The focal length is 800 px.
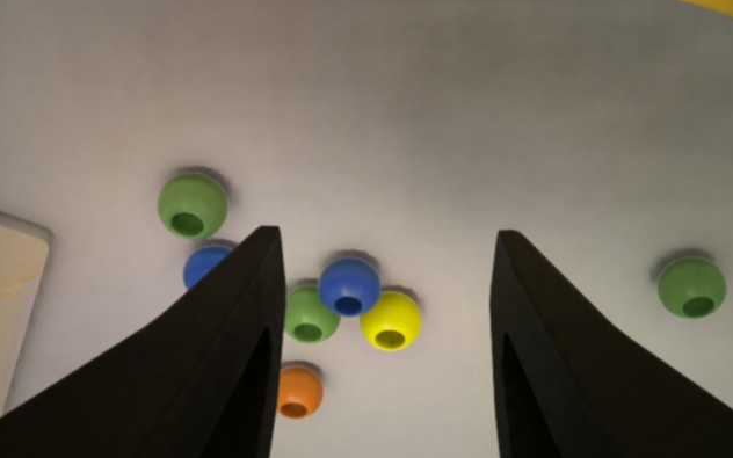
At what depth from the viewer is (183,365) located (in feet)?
0.235

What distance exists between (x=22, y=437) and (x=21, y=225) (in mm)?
190

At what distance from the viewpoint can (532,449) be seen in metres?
0.099

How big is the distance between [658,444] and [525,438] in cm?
4.1

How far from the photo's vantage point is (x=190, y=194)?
8.27 inches

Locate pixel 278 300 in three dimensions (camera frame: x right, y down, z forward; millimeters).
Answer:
(-12, 10, 113)

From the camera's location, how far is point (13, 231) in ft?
0.761

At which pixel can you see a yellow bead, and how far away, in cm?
(386, 321), 24.0 cm

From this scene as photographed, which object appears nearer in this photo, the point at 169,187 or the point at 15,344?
the point at 169,187

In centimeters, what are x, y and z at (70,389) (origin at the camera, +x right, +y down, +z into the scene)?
(-2.5, 1.4, 6.8)

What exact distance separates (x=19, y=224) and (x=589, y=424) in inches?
8.17

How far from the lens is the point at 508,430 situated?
10.1 cm

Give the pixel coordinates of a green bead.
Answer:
(203, 203)

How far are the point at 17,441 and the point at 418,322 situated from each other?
0.189 m

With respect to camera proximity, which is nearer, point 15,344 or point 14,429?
point 14,429

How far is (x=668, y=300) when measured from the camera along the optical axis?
23.0 centimetres

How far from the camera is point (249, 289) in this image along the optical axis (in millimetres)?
91

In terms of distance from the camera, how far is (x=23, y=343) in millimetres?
276

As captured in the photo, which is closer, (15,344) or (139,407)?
(139,407)
